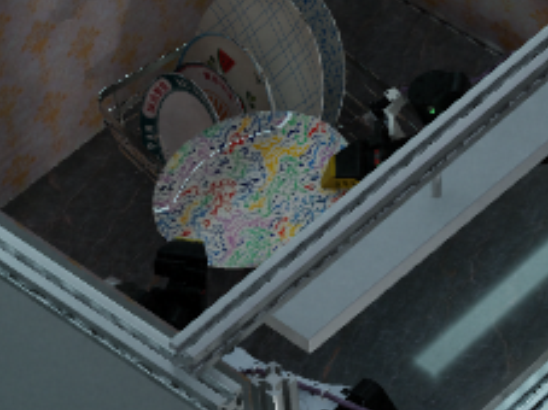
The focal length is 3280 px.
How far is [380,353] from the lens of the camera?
4.073m

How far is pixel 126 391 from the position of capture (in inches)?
118.62

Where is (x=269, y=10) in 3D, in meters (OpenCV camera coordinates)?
(-0.006, -0.250, 4.217)

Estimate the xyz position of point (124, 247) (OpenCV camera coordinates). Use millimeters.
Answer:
(-193, 55, 4228)

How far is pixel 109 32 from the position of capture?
430.3 cm

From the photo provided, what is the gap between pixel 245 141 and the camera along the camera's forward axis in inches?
158.41

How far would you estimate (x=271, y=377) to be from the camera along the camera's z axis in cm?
283.0

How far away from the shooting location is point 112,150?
4.353 m

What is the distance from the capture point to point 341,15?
4.508m

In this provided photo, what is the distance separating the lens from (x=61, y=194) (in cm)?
430.3

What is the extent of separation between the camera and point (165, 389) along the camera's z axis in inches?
112.78
